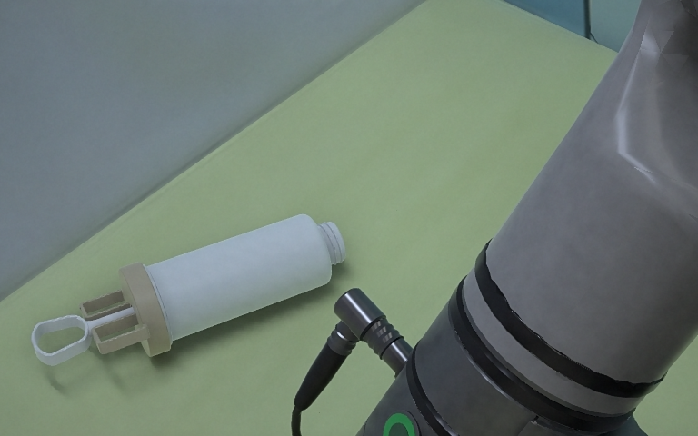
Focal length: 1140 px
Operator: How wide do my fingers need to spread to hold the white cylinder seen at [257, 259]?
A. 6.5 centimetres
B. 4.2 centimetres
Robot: B.
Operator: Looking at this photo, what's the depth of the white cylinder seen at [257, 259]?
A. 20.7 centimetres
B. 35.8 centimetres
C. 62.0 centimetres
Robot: C.
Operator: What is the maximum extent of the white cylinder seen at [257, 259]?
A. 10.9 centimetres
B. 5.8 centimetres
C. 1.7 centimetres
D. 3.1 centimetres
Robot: A.
